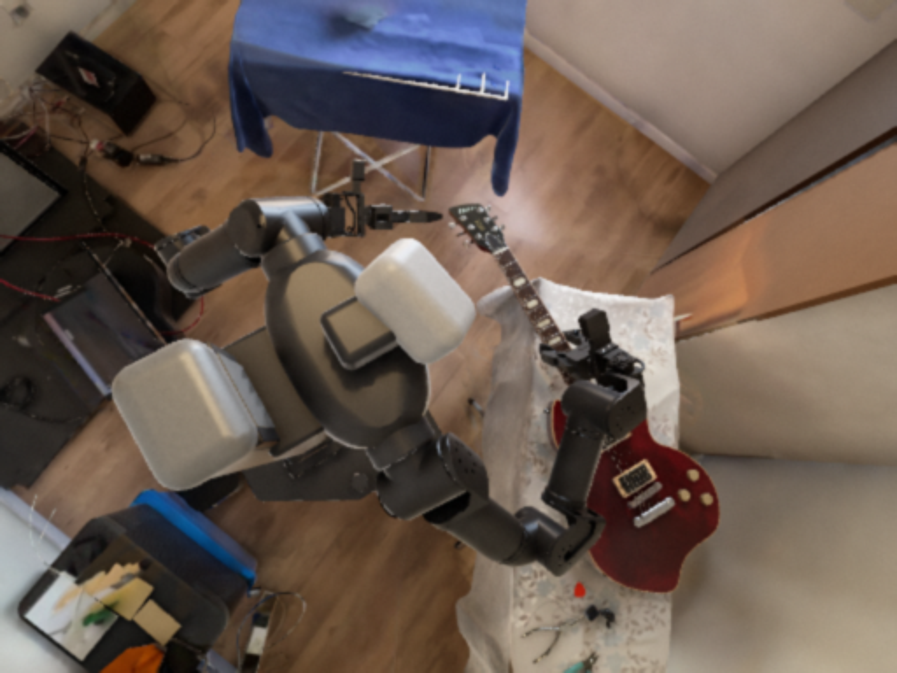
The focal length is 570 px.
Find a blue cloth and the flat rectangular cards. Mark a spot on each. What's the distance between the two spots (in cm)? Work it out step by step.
Blue cloth: at (282, 58), depth ≈ 144.5 cm
Flat rectangular cards: at (121, 598), depth ≈ 143.9 cm
Gap across the image ≈ 142.8 cm
Depth gap = 144.5 - 143.9 = 0.6 cm
Total distance = sqrt(gap across the image^2 + depth gap^2) = sqrt(142.8^2 + 0.6^2) = 142.8 cm
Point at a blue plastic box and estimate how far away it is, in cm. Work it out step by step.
Location: (200, 533)
Edges: (142, 491), (257, 575)
Size in the image = sqrt((257 - 142)^2 + (575 - 491)^2) = 142 px
Actual size ≈ 44.6 cm
Depth = focal length * actual size / size in the image = 570 * 44.6 / 142 = 179.0 cm
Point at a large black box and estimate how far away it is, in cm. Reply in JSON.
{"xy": [195, 572], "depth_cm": 157.3}
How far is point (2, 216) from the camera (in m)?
1.922
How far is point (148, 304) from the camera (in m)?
1.956
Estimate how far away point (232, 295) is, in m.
2.138
